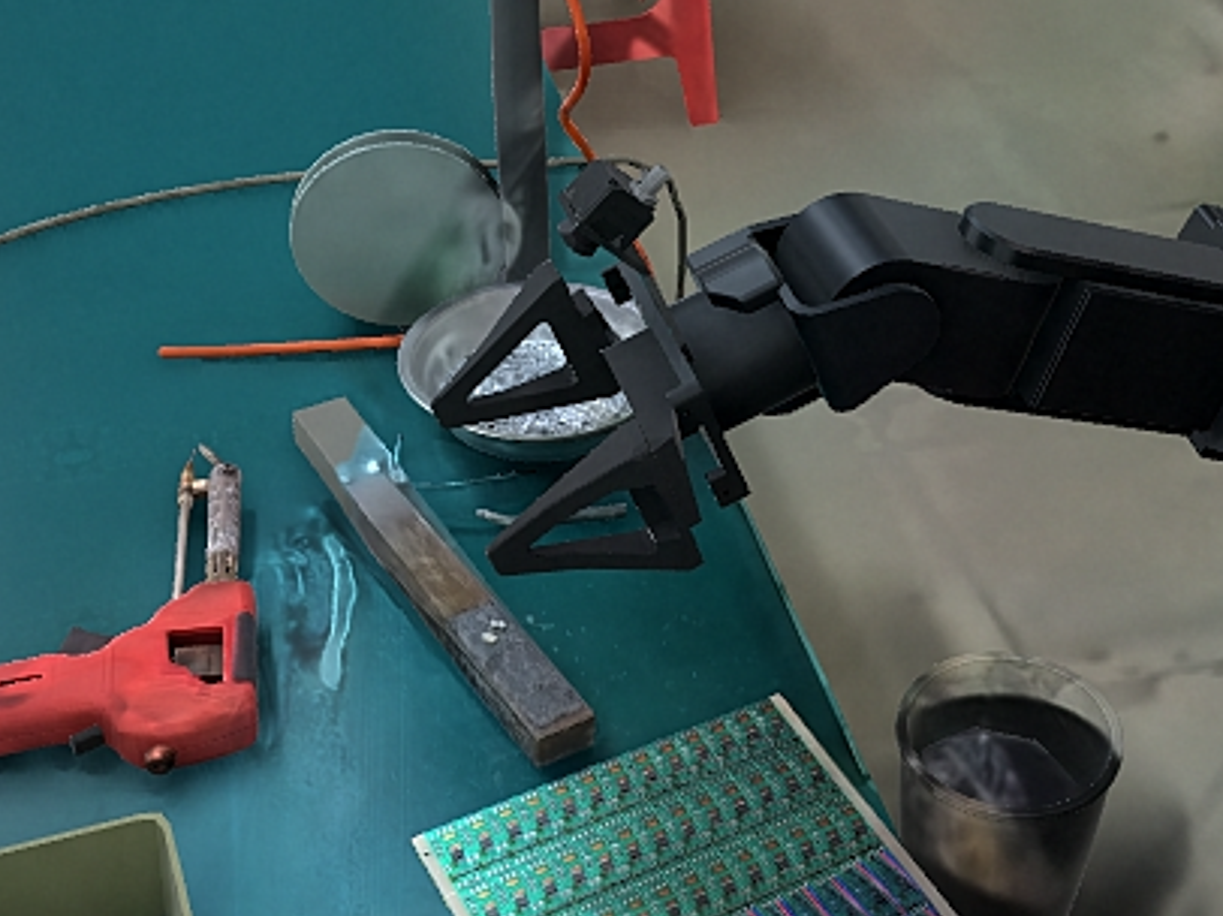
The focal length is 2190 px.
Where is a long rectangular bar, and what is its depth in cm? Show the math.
Location: (405, 531)
Endpoints: (412, 602), (469, 557)
Span in the image = sqrt((469 - 412)^2 + (602 - 557)^2) = 73 px
Actual span ≈ 3.1 cm
Depth = focal length * actual span / span in the image = 2190 * 3.1 / 73 = 93.0 cm
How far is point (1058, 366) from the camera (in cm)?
93.2
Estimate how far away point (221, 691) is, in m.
0.875
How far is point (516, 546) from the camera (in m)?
0.838
